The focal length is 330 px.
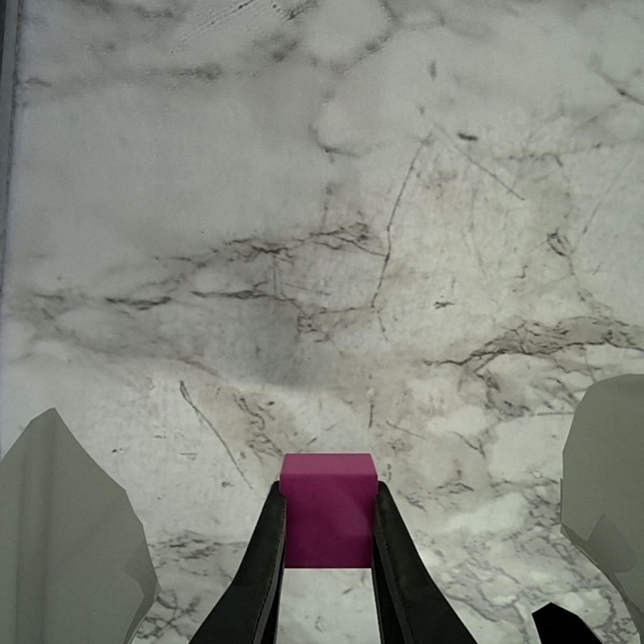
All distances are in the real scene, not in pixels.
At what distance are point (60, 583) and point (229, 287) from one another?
143 millimetres

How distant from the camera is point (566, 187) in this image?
0.483 feet

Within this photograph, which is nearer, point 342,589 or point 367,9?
point 367,9

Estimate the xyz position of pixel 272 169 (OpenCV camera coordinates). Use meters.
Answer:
(-0.022, -0.068, 0.147)

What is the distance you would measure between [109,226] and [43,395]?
8.6 centimetres

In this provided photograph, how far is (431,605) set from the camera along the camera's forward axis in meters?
0.07

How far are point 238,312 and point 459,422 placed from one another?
0.380ft

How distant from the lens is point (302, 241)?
14.9 centimetres

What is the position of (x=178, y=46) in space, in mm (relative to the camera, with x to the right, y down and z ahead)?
(-62, -119, 143)

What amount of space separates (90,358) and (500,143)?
210 millimetres

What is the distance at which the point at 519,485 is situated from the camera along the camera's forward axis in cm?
15.8

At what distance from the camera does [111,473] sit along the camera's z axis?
0.521 feet

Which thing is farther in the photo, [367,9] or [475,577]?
[475,577]

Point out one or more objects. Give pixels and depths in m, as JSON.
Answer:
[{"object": "magenta block", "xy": [327, 510], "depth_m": 0.100}]

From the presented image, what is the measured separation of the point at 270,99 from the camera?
14.4 centimetres

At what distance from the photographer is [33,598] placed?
1.4 cm

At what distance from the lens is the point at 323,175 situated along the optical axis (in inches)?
5.79
